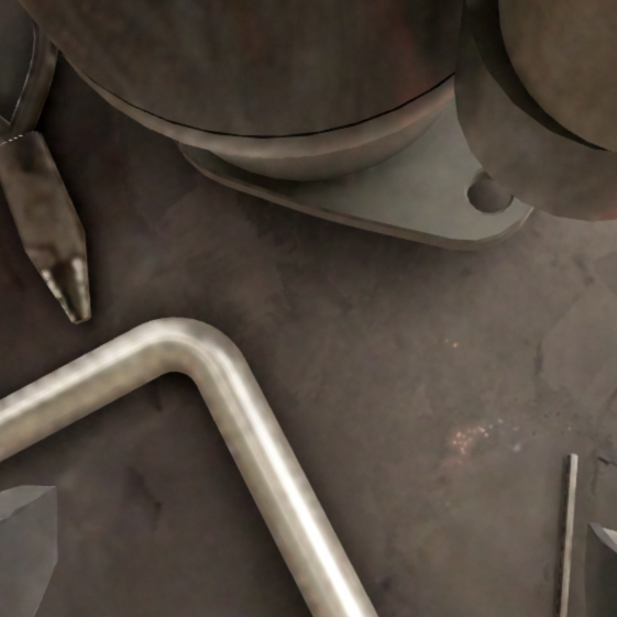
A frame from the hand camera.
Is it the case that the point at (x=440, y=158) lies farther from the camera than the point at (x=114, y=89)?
yes

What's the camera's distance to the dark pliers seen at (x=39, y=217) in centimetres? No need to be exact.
38 cm

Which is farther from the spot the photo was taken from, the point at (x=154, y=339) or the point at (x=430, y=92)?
the point at (x=154, y=339)

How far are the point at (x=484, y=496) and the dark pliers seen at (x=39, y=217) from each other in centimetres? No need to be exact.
17 cm

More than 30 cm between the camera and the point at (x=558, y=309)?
yes

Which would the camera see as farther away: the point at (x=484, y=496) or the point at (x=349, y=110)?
the point at (x=484, y=496)

